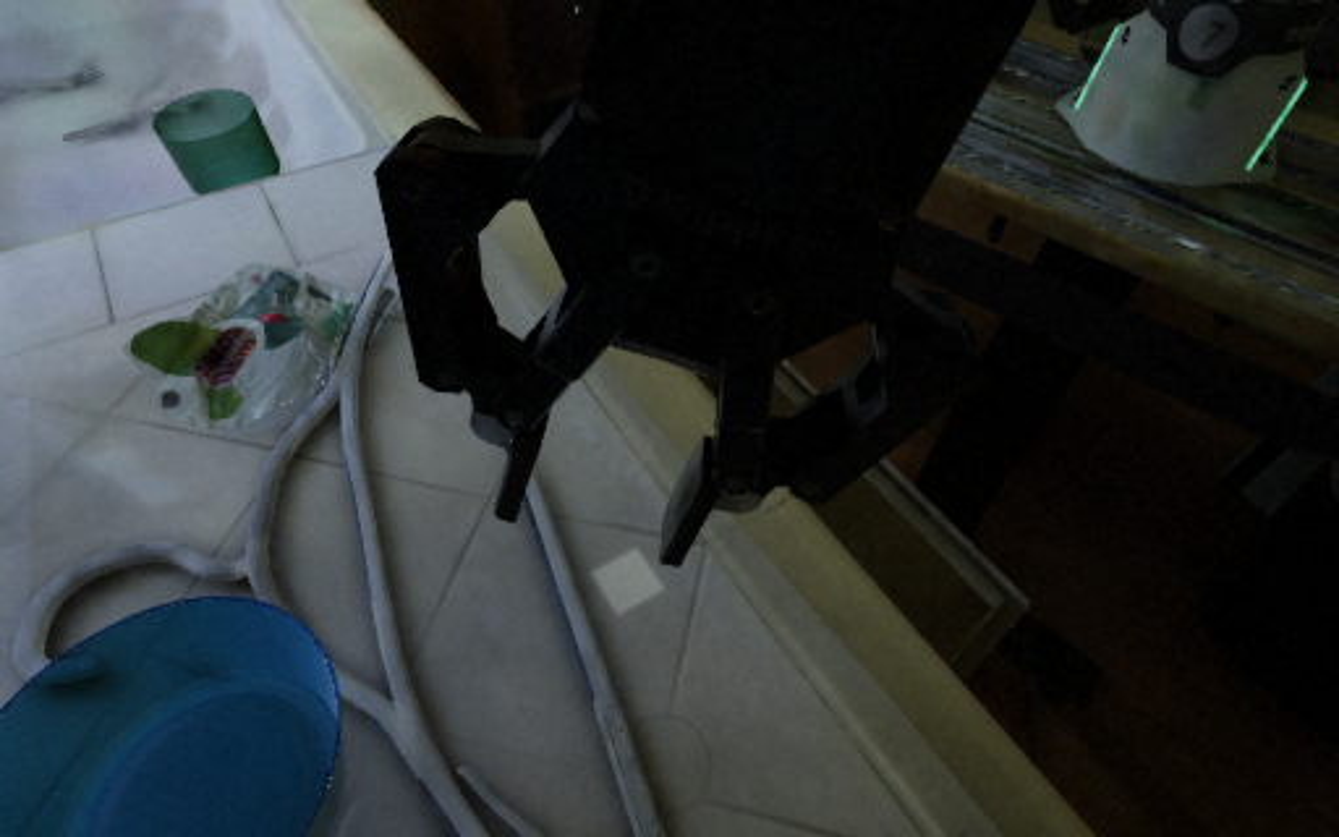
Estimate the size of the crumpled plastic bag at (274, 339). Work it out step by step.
True span ≈ 12.7 cm
Endpoints: (162, 410), (352, 291)
Span in the image = √((352 - 162)² + (410 - 291)²) = 224 px
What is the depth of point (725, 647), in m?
0.319
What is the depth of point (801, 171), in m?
0.123
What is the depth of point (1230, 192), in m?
0.652
